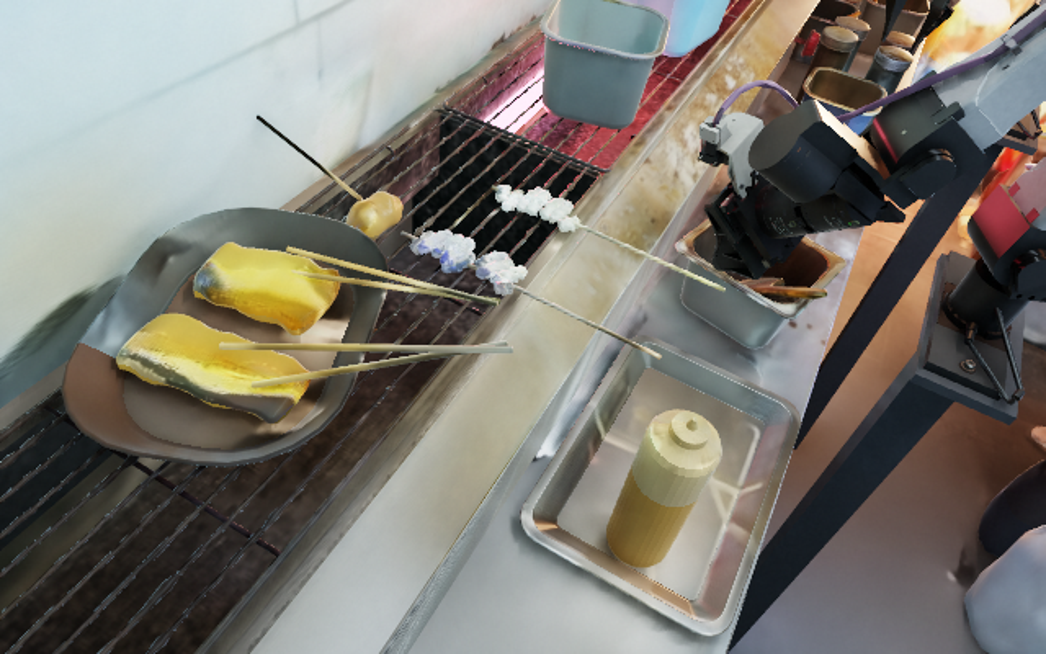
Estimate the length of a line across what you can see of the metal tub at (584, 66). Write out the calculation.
Actual size ~ 11.7 cm
Edges: (544, 48), (650, 72)
Size in the image = sqrt((650 - 544)**2 + (72 - 48)**2) = 109 px
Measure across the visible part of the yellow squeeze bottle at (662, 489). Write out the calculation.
Actual size ~ 6.4 cm
Edges: (627, 472), (694, 505)
Size in the image = sqrt((694 - 627)**2 + (505 - 472)**2) = 75 px
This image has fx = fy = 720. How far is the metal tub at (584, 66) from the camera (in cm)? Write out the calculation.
Distance from the camera = focal length * actual size / size in the image = 720 * 11.7 / 109 = 77.3 cm
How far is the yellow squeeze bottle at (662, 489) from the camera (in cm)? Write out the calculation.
Distance from the camera = focal length * actual size / size in the image = 720 * 6.4 / 75 = 61.4 cm
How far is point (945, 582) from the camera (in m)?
1.61
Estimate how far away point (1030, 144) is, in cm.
107.2
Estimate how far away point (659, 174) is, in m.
0.85
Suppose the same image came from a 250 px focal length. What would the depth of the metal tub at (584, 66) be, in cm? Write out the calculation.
Distance from the camera = focal length * actual size / size in the image = 250 * 11.7 / 109 = 26.8 cm
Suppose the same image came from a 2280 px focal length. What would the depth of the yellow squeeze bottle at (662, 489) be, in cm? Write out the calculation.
Distance from the camera = focal length * actual size / size in the image = 2280 * 6.4 / 75 = 194.6 cm
